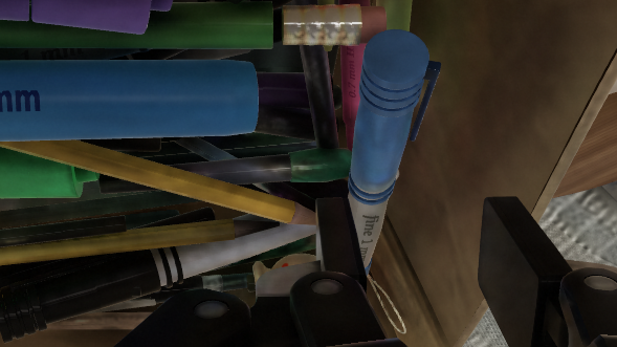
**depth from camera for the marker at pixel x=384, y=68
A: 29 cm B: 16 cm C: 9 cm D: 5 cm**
B

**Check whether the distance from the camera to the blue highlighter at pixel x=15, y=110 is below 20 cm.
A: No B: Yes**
B

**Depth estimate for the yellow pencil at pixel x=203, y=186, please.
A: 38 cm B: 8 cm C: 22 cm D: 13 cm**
C

